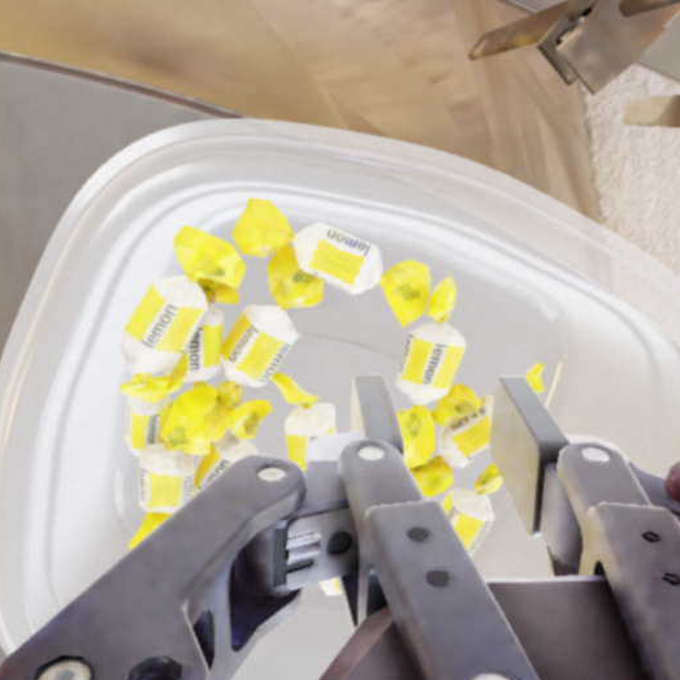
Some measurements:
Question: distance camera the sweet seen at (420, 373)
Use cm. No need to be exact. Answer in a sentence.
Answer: It's roughly 20 centimeters from the lens.

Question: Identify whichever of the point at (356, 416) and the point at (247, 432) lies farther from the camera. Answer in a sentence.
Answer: The point at (247, 432) is the farther one.

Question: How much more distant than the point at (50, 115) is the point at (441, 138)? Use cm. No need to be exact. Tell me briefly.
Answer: About 72 centimeters.

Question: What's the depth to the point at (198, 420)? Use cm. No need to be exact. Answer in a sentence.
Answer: It's roughly 20 centimeters from the lens.

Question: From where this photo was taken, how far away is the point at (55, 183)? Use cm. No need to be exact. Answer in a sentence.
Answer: It's about 19 centimeters away.

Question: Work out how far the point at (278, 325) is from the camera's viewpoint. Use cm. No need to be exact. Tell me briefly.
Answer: Looks like 19 centimeters.

